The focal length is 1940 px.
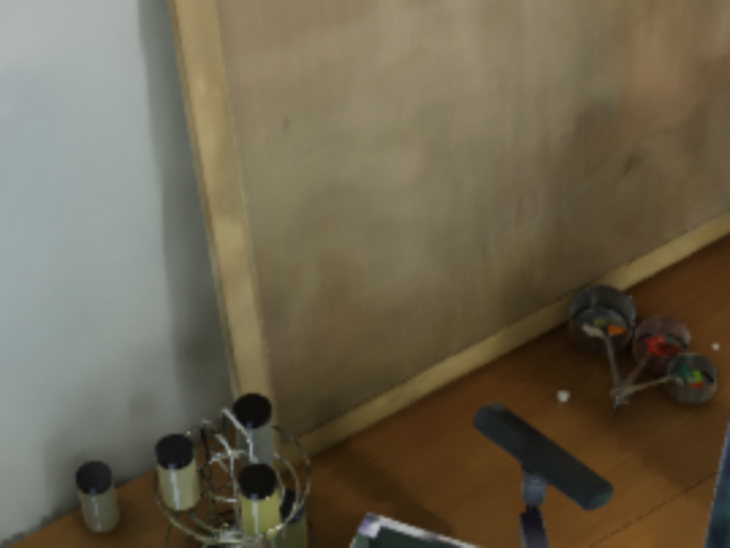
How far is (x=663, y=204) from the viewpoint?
2564 millimetres

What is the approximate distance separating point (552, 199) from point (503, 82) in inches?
8.72

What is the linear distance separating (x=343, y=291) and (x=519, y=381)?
0.33 metres

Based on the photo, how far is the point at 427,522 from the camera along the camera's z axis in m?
2.35

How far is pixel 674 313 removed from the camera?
8.471ft

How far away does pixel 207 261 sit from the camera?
7.436 ft

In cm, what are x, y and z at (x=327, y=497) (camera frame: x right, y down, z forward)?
(-4.7, 27.6, 238.0)

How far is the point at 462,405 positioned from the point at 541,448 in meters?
0.38

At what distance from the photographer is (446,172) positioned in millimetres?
2287

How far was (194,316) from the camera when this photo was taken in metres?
2.31

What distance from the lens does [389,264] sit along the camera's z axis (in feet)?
7.60

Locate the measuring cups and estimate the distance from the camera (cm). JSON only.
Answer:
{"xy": [598, 302], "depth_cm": 257.7}

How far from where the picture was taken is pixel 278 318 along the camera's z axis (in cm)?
225.5

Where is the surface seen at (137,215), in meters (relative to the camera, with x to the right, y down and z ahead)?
(-0.254, -0.065, 2.148)

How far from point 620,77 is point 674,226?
305mm
